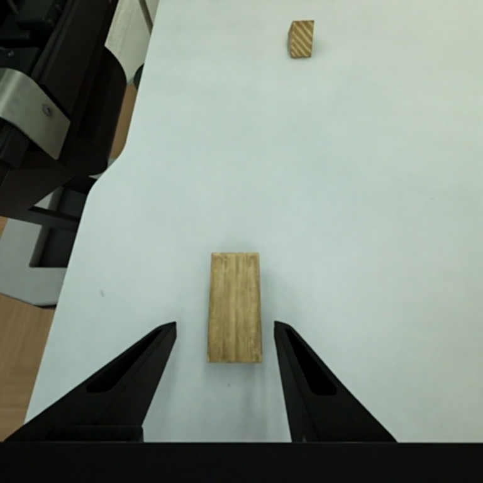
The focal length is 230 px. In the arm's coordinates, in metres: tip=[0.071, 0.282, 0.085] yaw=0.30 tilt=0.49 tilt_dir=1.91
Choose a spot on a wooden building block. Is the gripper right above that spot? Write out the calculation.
Wooden building block: pixel (304, 27)
Spot straight below the gripper: (226, 331)
Offset right in the picture ≈ 0.079 m
Offset up in the picture ≈ 0.319 m
Picture right, in the arm's axes = (cos(yaw), sin(yaw)) = (cos(0.30), sin(0.30)) = (0.955, 0.296)
Picture up, in the arm's axes = (-sin(yaw), cos(yaw)) = (-0.296, 0.955)
Move = offset right × picture right + offset up × picture up = 0.079 × (0.955, 0.296) + 0.319 × (-0.296, 0.955) = (-0.019, 0.328) m
Goal = tip + move = (0.071, 0.282) + (-0.019, 0.328) = (0.052, 0.610) m
Distance to move = √((-0.019)² + 0.328²) = 0.329 m
Lined up (within 0.02 m)? 0.329 ≥ 0.02, so no
